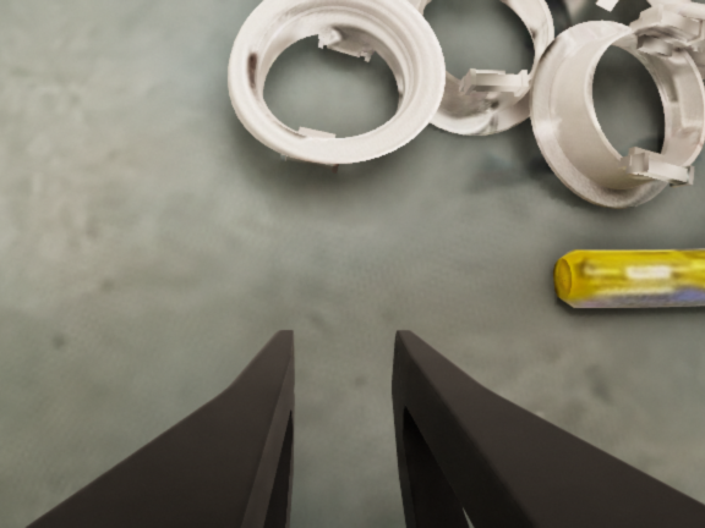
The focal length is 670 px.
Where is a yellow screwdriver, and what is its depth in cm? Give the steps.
Location: (579, 285)
Opposite edges: (666, 249), (666, 306)
Apparent span = 306 - 249 = 57 px
Actual span ≈ 1.8 cm
Distance from the camera = focal length · actual span / apparent span = 670 · 1.8 / 57 = 21.2 cm
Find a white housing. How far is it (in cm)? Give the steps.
Location: (563, 92)
Opposite edges: (618, 23), (620, 208)
Apparent span = √((620 - 618)² + (208 - 23)²) = 185 px
Actual span ≈ 6.1 cm
Distance from the camera = focal length · actual span / apparent span = 670 · 6.1 / 185 = 22.1 cm
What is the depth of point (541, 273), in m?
0.222
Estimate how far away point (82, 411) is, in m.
0.200
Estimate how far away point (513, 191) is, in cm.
22.6
